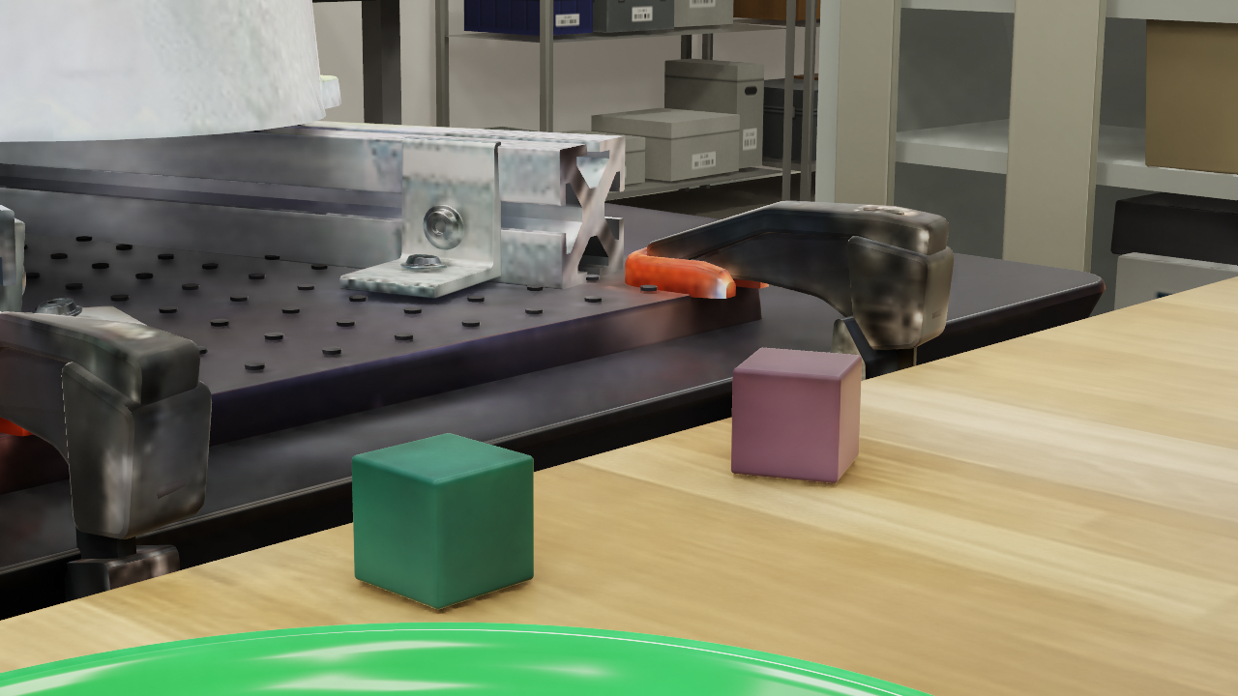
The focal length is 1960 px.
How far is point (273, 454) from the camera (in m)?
0.472
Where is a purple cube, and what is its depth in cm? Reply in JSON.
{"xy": [809, 413], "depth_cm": 44.8}
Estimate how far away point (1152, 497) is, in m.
0.444
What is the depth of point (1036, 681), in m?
0.337
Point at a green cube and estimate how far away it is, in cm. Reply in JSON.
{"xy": [460, 510], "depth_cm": 36.7}
